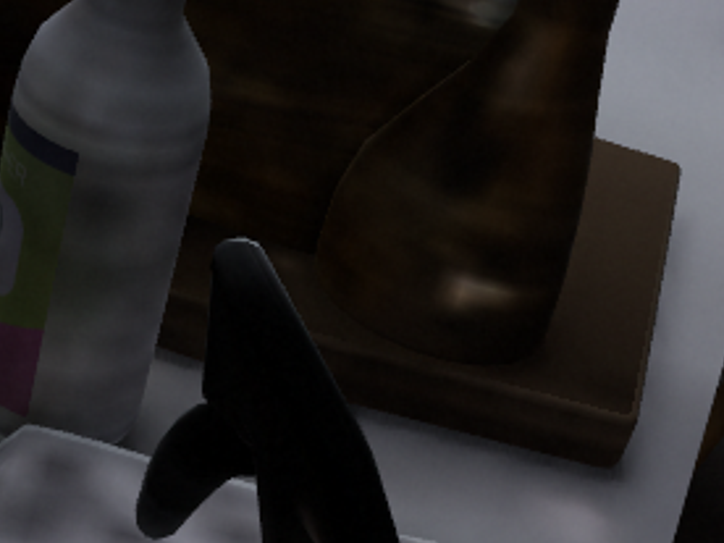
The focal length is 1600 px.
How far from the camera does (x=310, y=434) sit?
10.41 inches

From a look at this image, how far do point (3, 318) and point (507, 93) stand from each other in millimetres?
207

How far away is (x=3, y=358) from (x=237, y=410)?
0.280m

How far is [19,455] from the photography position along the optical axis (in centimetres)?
51.9

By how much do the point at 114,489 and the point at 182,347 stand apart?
125 mm

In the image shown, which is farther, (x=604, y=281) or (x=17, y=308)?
(x=604, y=281)

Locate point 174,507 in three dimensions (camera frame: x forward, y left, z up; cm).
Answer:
(31.2, 3.6, -4.6)

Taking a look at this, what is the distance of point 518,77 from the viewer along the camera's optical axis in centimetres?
61.2

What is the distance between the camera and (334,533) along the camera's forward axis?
0.259 meters

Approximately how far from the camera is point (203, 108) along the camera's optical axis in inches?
20.46

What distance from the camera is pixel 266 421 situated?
0.901 ft

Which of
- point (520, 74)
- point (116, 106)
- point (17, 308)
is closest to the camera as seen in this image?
point (116, 106)

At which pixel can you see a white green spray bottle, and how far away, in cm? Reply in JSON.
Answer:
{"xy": [87, 310], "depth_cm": 53.0}

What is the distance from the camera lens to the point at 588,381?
65.4cm

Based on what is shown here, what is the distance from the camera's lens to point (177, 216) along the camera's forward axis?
20.97 inches

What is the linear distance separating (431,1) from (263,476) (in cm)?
38.8

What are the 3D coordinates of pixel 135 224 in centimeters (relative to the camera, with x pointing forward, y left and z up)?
(51.8, 7.3, 1.5)

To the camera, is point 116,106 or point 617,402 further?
point 617,402
